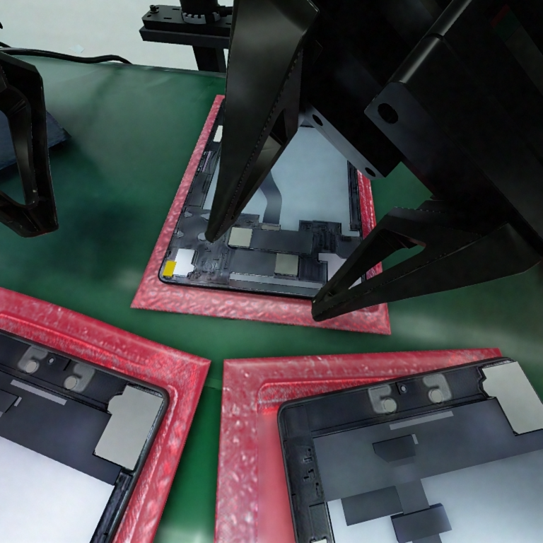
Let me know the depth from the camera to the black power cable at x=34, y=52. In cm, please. 22.9
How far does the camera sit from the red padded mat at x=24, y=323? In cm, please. 13.3
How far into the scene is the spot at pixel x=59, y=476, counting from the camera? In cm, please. 10.2
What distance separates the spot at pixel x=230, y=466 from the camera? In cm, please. 10.6
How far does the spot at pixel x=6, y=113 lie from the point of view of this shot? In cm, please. 9.0
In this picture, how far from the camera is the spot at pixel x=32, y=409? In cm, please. 11.1
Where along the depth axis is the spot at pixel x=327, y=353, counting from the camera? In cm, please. 13.4
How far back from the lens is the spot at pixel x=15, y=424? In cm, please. 10.9
